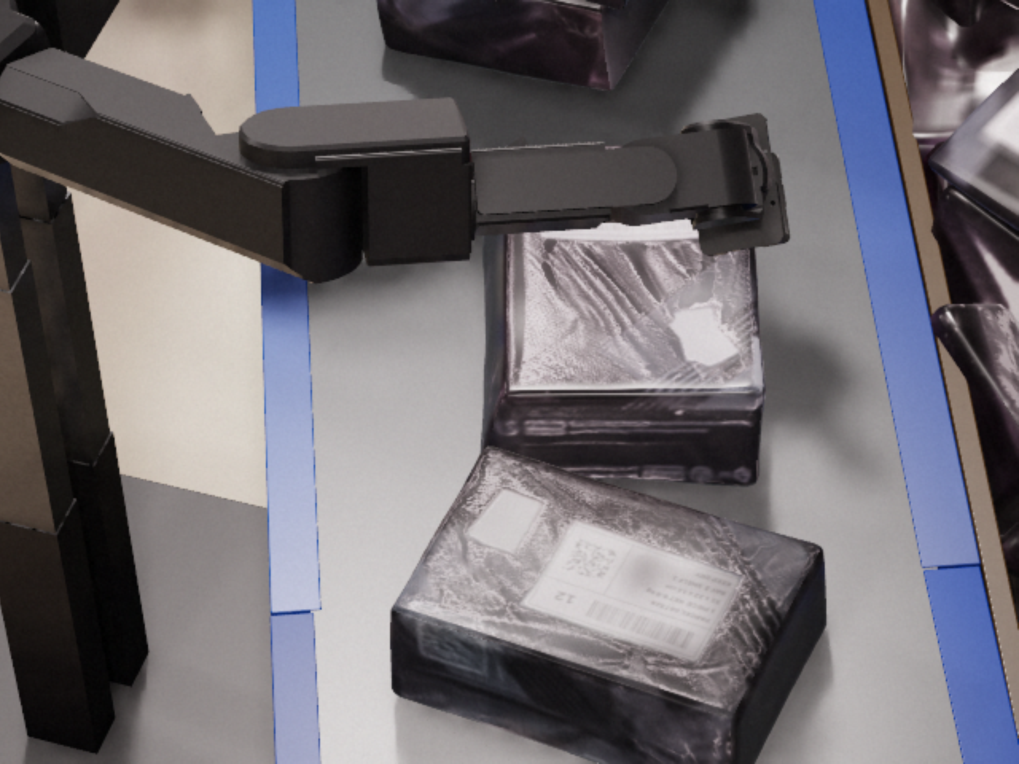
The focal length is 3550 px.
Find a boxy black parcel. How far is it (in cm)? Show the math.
Pixel: (648, 629)
Edge pixels: (417, 566), (797, 681)
Size in pixels = √((797 - 417)² + (681 - 566)²) = 397 px
Actual size ≈ 31.8 cm
Depth = focal length × actual size / size in pixels = 3550 × 31.8 / 397 = 284.4 cm
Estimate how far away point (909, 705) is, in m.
2.865
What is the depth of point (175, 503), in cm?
395.9
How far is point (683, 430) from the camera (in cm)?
297.8
